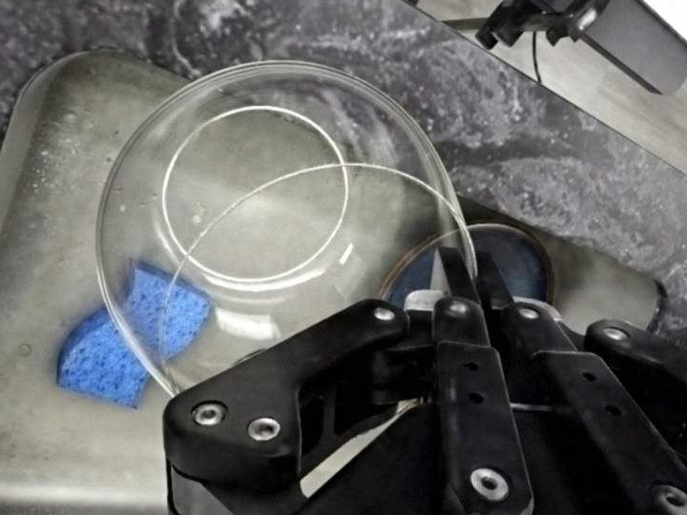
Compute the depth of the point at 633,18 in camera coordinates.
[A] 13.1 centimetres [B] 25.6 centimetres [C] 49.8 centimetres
C
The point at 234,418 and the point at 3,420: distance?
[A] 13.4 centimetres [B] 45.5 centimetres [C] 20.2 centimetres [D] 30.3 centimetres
B
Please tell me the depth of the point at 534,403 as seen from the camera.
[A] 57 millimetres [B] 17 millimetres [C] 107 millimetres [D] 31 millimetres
C
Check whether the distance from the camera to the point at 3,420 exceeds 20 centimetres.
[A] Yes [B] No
A
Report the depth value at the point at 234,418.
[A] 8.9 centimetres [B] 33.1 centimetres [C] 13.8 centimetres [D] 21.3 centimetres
A
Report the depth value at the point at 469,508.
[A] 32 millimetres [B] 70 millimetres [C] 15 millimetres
B
